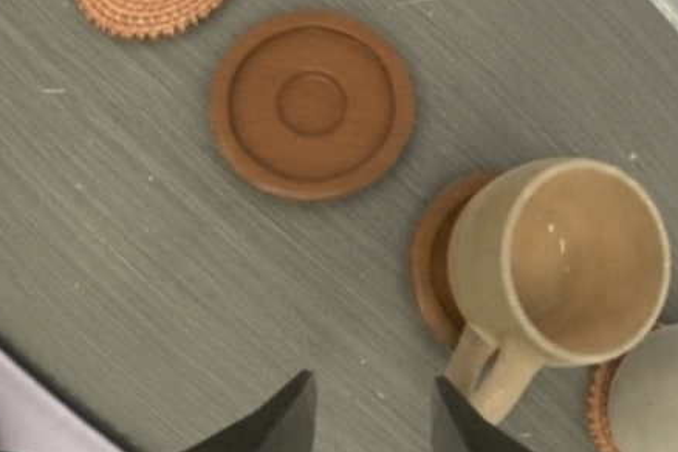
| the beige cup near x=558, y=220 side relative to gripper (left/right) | right |
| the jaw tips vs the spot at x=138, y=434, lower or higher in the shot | higher |
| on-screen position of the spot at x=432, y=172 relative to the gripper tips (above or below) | above |
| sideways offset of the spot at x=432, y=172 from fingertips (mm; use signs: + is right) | 31 |
